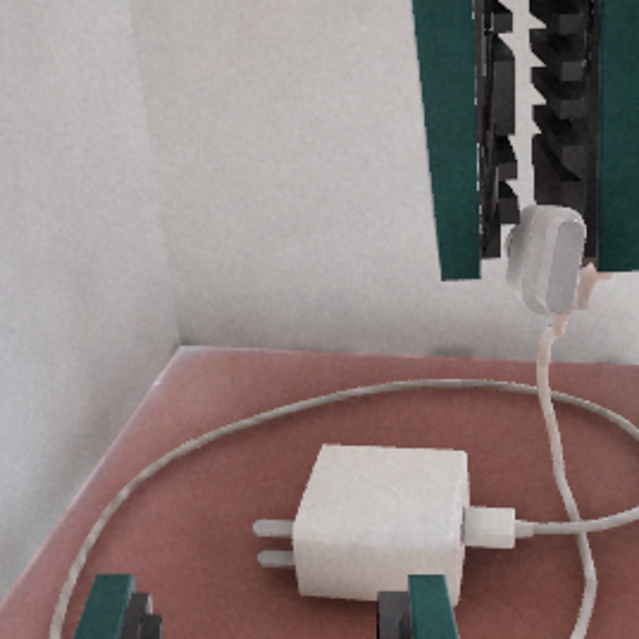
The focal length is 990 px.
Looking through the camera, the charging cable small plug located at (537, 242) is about 0.09 m away.
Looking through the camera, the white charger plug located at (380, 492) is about 0.33 m away.
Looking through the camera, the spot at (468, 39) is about 0.09 m away.
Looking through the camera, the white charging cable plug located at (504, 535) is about 0.32 m away.
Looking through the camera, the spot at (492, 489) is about 0.37 m away.
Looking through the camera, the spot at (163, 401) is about 0.45 m away.
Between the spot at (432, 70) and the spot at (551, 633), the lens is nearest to the spot at (432, 70).
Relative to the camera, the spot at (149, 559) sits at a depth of 0.36 m.
